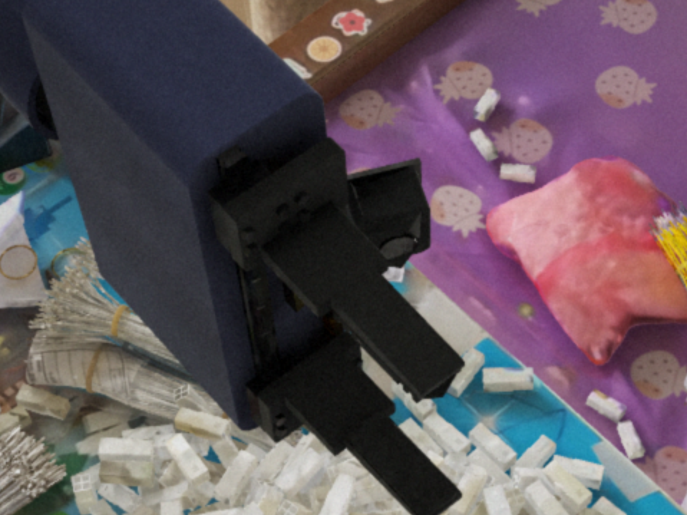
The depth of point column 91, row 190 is 564mm.
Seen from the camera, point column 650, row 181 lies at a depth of 1277mm.
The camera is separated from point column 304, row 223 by 492mm.
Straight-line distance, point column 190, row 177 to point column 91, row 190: 100mm.
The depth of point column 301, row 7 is 1736mm.
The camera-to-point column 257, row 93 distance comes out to 482mm.
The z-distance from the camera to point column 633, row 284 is 1236mm.
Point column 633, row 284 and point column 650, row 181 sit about 88mm from each other.
